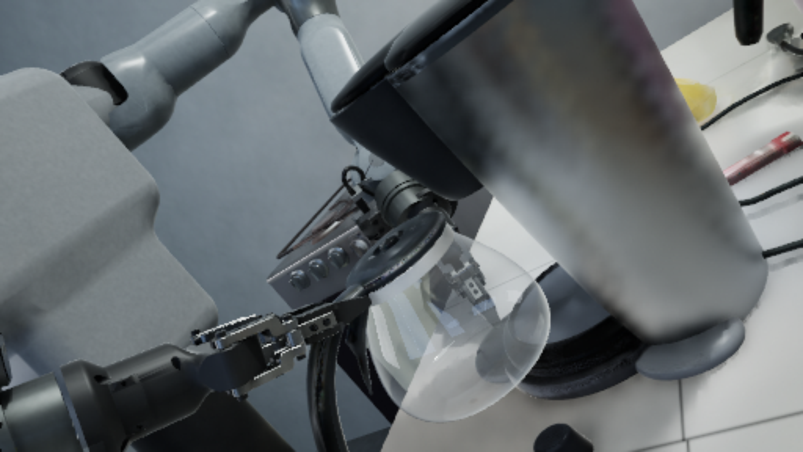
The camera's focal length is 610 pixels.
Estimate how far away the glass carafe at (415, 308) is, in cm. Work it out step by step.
Actual size ≈ 15.3 cm
Endpoints: (353, 267), (520, 380)
Size in the image = √((520 − 353)² + (380 − 267)²) = 202 px
Depth = focal length × actual size / size in the image = 610 × 15.3 / 202 = 46.2 cm
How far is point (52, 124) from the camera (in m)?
0.69
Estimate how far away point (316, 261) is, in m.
1.41
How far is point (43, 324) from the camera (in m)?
0.61
